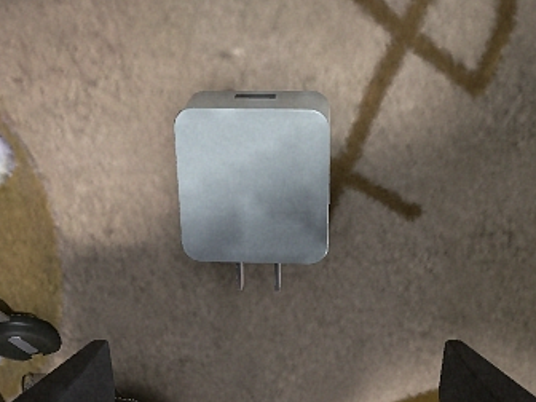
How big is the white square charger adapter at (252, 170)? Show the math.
Actual span ≈ 5.4 cm
Opposite edges: (252, 90), (252, 262)
Span in the image = 262 - 90 = 172 px
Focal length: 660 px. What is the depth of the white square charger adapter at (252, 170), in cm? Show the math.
Distance = focal length × actual span / span in the image = 660 × 5.4 / 172 = 20.7 cm
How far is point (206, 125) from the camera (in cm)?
19.4
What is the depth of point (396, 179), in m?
0.227
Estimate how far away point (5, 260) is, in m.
0.245
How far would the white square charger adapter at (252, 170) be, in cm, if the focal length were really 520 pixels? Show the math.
Distance = focal length × actual span / span in the image = 520 × 5.4 / 172 = 16.3 cm
